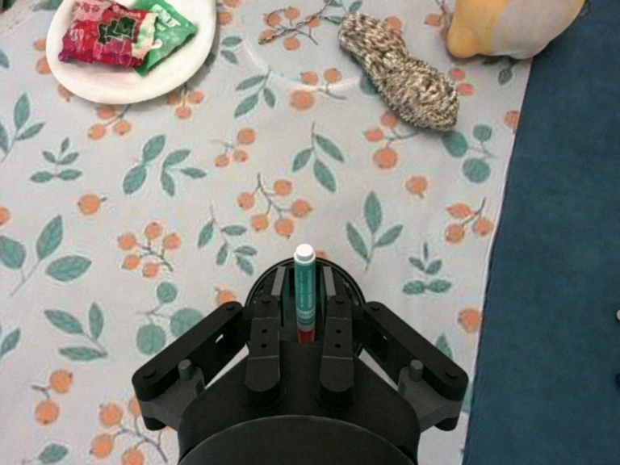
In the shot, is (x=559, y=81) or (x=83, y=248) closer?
(x=83, y=248)

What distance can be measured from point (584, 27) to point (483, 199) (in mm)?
282

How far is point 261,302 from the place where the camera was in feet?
0.527

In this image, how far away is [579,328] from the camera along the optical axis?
30.5 centimetres

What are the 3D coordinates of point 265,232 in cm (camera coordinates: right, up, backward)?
(-4.9, 0.0, -32.9)

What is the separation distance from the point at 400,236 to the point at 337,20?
288mm

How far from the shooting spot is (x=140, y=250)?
1.070 ft

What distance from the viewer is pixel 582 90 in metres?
0.365

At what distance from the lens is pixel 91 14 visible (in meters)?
0.365

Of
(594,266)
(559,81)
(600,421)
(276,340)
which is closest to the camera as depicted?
(276,340)

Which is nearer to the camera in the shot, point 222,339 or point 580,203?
point 222,339

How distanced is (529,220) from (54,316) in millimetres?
519

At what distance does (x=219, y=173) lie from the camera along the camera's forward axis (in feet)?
1.131

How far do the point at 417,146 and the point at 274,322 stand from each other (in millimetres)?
293

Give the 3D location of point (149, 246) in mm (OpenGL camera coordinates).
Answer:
(-175, -15, -327)

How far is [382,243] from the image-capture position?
12.82 inches

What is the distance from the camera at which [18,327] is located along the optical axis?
31.0cm
